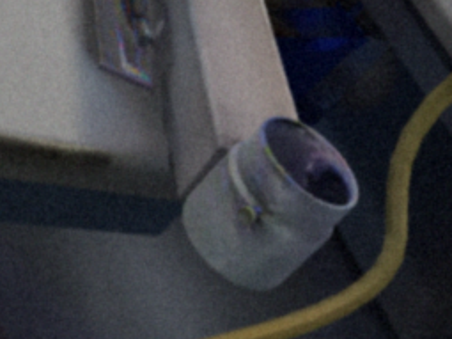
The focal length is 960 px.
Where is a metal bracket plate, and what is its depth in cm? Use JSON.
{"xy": [124, 20], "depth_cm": 99.5}
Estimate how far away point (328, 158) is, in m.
0.830
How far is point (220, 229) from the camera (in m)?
0.781
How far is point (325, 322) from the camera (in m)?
0.571
